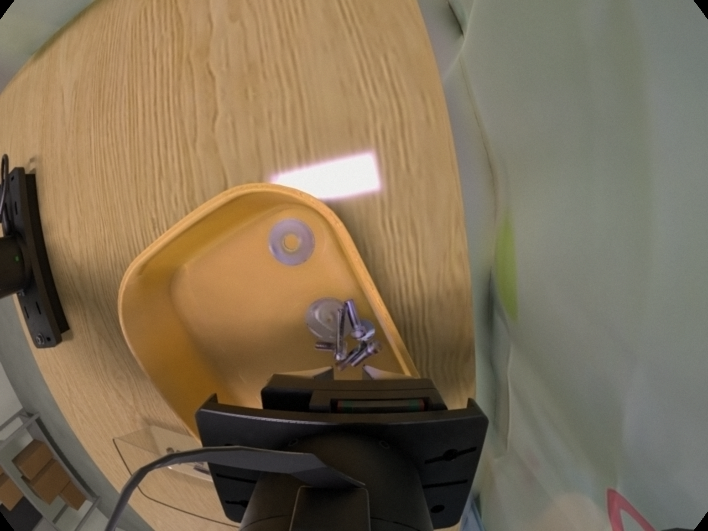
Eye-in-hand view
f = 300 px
**Compute the depth of the spot at <343, 235> in camera coordinates.
A) 25.1 inches
B) 11.6 inches
C) 5.3 inches**
C)

**Camera distance of the purple-grey washer at <274, 240>?
A) 7.6 inches
B) 4.6 inches**
A)

**Depth of the bolt at <339, 356> from the viewer?
A) 7.8 inches
B) 15.9 inches**
A)

